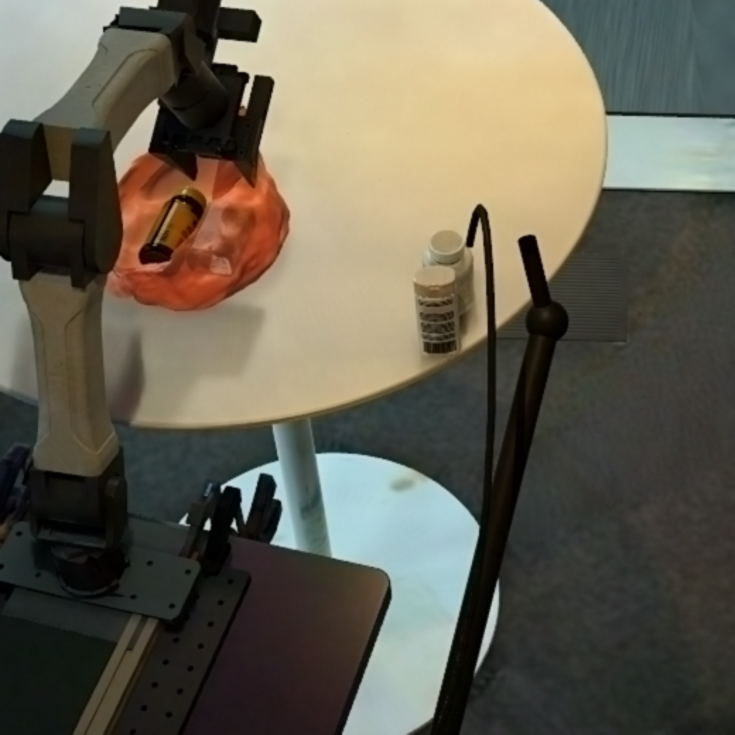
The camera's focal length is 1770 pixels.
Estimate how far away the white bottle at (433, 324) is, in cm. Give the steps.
True span: about 4.6 cm
Endpoints: (417, 326), (459, 323)
Span in the image = sqrt((459 - 417)^2 + (326 - 323)^2) = 42 px
Depth = focal length * true span / span in the image = 1770 * 4.6 / 42 = 193.9 cm
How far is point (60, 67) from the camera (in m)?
2.27
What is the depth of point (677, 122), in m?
3.72
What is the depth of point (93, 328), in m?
1.58
